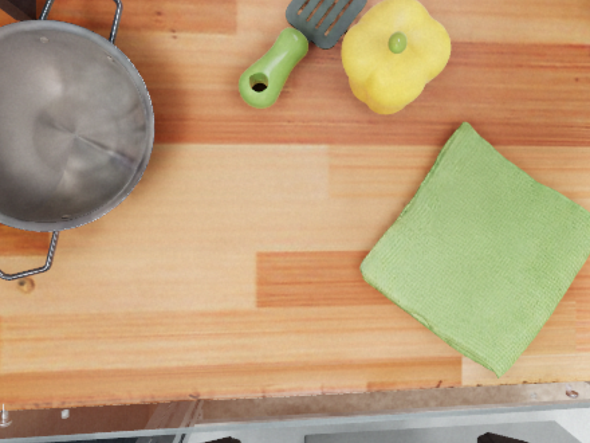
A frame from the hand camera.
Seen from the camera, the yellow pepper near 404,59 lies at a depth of 19.1 cm.
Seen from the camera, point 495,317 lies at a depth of 24.9 cm.
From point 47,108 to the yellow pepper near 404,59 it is 18.8 cm.
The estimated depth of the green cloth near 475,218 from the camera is 24.6 cm.
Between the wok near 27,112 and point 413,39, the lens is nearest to point 413,39.
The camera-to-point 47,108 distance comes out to 24.3 cm.
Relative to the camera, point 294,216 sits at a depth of 24.9 cm.
